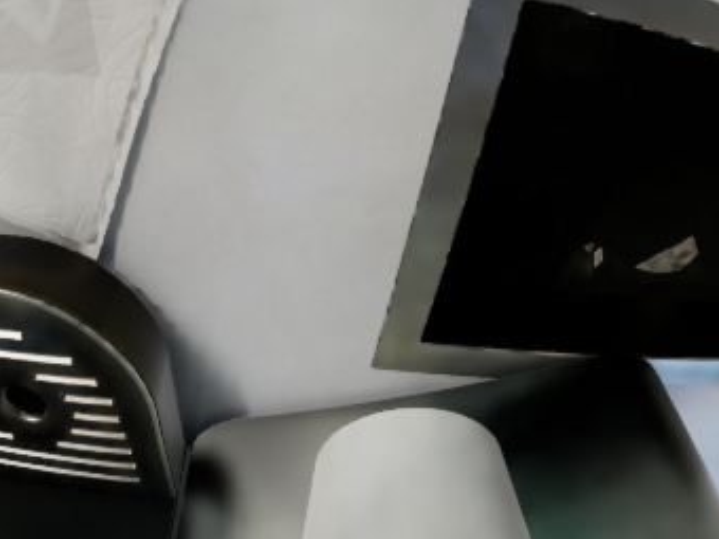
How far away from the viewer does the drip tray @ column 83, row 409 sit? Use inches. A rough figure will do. Approx. 9 inches.
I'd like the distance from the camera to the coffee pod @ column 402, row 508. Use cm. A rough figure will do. Approx. 10 centimeters.
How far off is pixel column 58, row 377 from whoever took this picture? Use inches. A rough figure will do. Approx. 9 inches.
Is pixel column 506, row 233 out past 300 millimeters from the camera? Yep.
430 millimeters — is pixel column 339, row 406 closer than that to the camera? Yep.
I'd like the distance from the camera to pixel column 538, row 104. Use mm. Approx. 423 millimeters.
